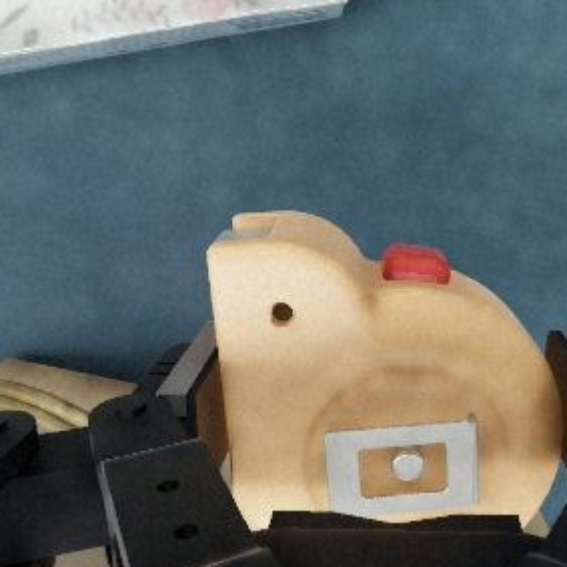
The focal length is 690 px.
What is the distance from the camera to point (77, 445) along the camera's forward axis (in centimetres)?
11.3

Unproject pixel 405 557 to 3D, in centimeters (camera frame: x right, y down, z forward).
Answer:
(1.4, 3.1, 7.7)

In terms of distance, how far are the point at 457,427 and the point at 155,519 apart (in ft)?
0.206

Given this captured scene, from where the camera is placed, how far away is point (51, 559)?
115mm

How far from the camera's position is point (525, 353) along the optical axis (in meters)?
0.124

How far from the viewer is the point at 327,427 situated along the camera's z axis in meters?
0.128

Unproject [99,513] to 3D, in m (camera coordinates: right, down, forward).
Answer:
(-0.026, 0.034, 0.110)

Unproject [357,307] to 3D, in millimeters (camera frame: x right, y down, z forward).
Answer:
(14, 4, 121)

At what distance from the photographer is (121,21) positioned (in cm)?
22.6

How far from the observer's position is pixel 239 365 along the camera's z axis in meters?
0.125

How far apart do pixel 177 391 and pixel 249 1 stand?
0.486 feet

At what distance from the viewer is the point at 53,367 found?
11.97 inches

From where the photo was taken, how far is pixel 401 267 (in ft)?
0.422

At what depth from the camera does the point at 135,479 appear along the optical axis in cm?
8.5
